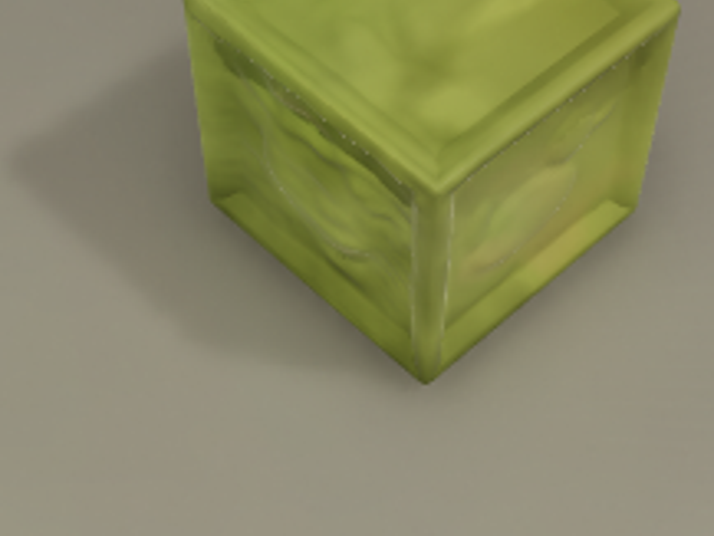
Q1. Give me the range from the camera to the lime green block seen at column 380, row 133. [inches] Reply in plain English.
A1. I'd say 9.5 inches.

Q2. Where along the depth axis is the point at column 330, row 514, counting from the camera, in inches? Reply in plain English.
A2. 10.5 inches or so.

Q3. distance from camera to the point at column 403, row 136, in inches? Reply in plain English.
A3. I'd estimate 9.6 inches.

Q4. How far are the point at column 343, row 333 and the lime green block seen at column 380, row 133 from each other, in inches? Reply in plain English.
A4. Somewhere around 2.1 inches.

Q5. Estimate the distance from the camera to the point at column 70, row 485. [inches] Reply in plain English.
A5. The depth is 10.7 inches.

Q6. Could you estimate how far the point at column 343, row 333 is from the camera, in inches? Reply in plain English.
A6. It's 11.3 inches away.

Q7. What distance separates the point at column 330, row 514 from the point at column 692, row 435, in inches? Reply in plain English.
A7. Approximately 2.4 inches.

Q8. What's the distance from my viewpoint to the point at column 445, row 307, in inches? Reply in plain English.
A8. 10.7 inches, roughly.

